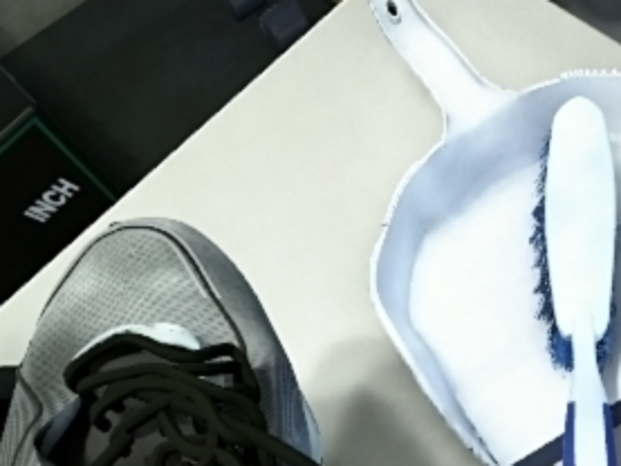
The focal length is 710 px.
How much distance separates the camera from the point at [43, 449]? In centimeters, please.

17.5 cm, roughly.

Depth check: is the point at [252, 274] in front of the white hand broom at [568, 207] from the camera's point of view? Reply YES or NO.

NO

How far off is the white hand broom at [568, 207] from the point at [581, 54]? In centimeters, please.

18.3 cm or so.

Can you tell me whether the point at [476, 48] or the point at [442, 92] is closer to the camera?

The point at [442, 92].

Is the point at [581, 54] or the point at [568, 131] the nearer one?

The point at [568, 131] is closer to the camera.

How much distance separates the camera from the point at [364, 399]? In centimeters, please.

Approximately 46.1 cm.

